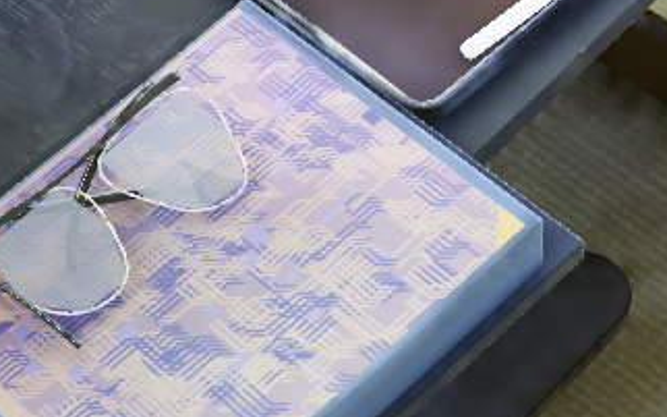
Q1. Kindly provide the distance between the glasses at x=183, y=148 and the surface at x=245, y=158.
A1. 3.3 centimeters

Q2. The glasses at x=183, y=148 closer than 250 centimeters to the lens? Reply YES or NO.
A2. YES

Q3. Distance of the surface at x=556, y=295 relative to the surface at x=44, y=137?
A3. 79.5 centimeters

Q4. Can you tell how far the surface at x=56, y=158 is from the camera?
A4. 101.9 centimeters

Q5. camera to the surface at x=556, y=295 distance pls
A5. 180.3 centimeters

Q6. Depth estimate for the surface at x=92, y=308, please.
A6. 97.0 centimeters

